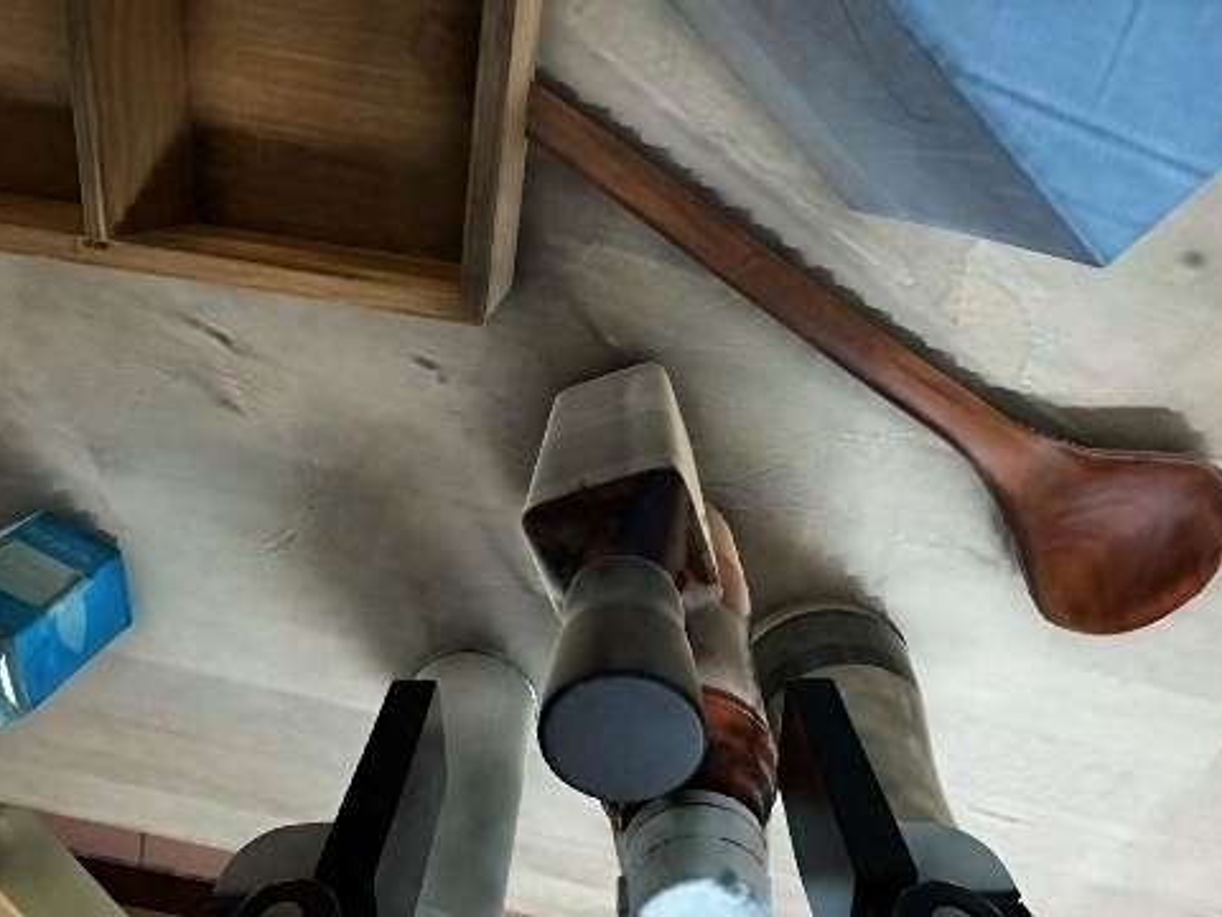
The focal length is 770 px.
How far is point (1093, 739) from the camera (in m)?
0.306
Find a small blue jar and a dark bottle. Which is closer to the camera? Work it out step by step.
Small blue jar: at (67, 587), depth ≈ 25.7 cm
Dark bottle: at (589, 472), depth ≈ 17.9 cm
Depths: 17.9 < 25.7
Closer to the camera: dark bottle
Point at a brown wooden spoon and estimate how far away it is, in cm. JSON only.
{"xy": [1083, 546], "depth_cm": 26.8}
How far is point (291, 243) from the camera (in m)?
0.224
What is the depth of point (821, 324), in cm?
23.4
